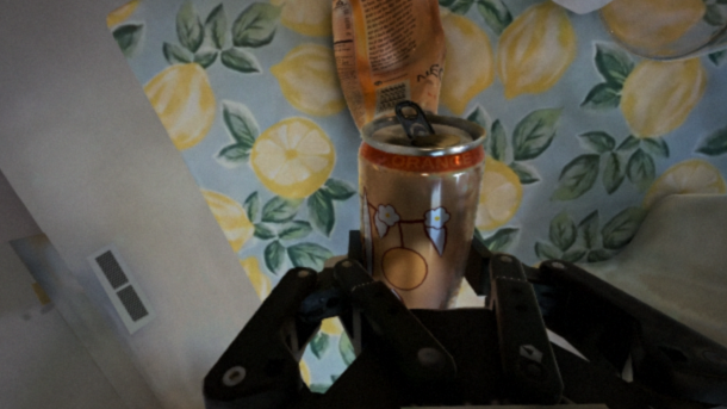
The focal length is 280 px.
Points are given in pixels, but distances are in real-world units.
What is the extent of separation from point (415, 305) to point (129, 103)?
1268 millimetres

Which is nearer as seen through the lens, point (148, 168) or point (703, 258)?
point (703, 258)

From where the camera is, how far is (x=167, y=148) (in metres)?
1.00

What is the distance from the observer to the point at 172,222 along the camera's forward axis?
1.04 metres

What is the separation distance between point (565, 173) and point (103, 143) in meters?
1.37

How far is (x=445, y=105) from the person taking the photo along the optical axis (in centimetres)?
26.1

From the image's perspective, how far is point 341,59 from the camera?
23.8 cm

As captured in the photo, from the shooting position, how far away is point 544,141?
0.27 m

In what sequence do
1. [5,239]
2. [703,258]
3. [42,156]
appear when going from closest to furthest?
1. [703,258]
2. [5,239]
3. [42,156]

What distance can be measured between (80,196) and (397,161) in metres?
1.41

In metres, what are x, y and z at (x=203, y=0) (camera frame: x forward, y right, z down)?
(0.244, -0.143, -0.182)

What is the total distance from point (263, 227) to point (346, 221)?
0.270ft

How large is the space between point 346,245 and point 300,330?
0.541ft

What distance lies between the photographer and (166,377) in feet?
3.72

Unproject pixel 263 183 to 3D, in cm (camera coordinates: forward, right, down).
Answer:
(26.9, -9.7, -2.1)

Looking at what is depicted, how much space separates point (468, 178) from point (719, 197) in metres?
0.28

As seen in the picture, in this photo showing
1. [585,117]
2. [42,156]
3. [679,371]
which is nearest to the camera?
[679,371]

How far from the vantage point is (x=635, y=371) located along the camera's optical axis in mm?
80

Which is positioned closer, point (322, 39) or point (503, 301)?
point (503, 301)

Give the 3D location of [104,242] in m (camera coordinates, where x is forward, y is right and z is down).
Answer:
(1.047, -0.996, 0.147)

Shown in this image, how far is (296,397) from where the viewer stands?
0.242 feet

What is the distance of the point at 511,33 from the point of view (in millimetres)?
252

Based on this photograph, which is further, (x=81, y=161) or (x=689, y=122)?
(x=81, y=161)
